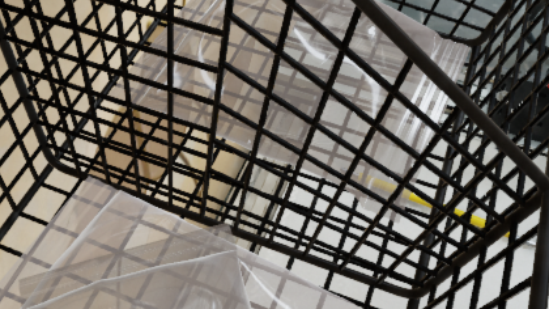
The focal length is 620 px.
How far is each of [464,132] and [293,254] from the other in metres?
0.47

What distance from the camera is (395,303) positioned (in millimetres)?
516

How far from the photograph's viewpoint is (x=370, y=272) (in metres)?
0.53

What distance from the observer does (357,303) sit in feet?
0.62

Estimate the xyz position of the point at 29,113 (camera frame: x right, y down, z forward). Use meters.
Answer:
(-0.077, -0.013, 0.190)

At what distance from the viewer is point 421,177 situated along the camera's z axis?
0.59 meters

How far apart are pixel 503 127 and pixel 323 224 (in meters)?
0.06

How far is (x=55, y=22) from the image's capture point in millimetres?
152

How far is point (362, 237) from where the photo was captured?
17.6cm

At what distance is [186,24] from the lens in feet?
0.45

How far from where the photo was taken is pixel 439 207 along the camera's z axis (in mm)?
154

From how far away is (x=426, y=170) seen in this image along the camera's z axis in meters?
0.60

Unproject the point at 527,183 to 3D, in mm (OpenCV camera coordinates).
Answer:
(233, 27, 593)

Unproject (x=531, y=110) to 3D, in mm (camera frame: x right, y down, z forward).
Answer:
(67, -12, 167)
